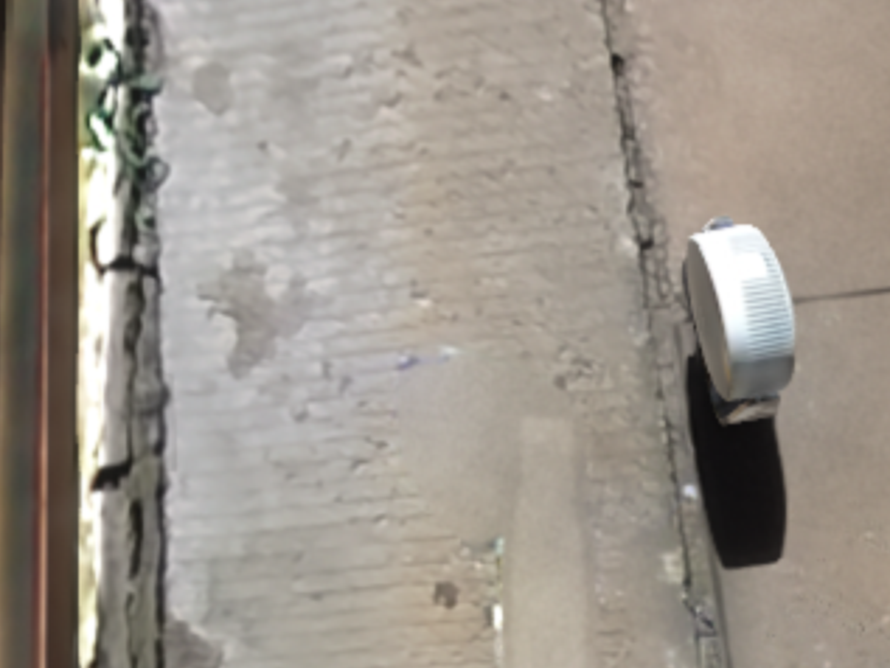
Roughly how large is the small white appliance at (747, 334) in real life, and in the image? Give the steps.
True span ≈ 20.6 cm
Edges: (718, 216), (768, 415)
Span in the image = √((768 − 718)² + (415 − 216)²) = 205 px
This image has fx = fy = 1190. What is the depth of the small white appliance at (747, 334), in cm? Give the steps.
Depth = focal length × true span / span in the image = 1190 × 20.6 / 205 = 119.6 cm
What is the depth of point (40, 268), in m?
1.354
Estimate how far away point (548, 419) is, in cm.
131.2
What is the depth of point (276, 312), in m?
1.403
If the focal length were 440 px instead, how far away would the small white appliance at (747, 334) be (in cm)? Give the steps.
Depth = focal length × true span / span in the image = 440 × 20.6 / 205 = 44.2 cm
